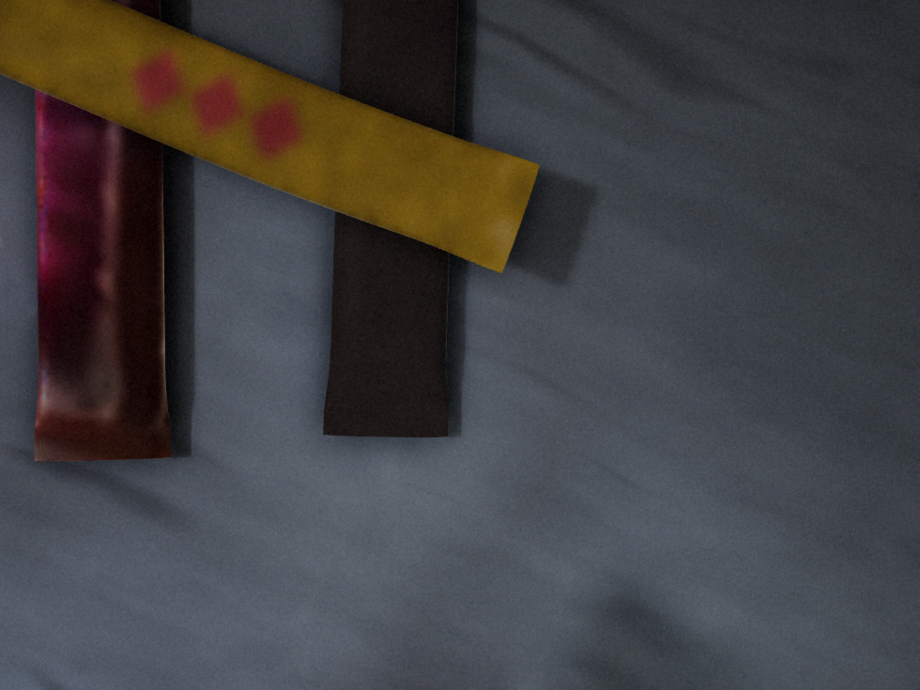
I want to know the distance between the gripper fingertips and the magenta snack packet located at 98,162.
Answer: The fingertips are 12.1 centimeters from the magenta snack packet located at 98,162.
To center the gripper on the long yellow snack pack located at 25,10, go left or right?
Answer: left
I need the approach-axis distance from the fingertips to the spot at pixel 62,92.
Answer: Still 9.3 centimeters.
Along the gripper's pointing direction, would the spot at pixel 411,18 lie beyond a 20 centimeters advance?
Answer: Nope.
What lateral offset separates the spot at pixel 62,92 from the gripper's fingertips?
Answer: It's 7.2 centimeters to the left.
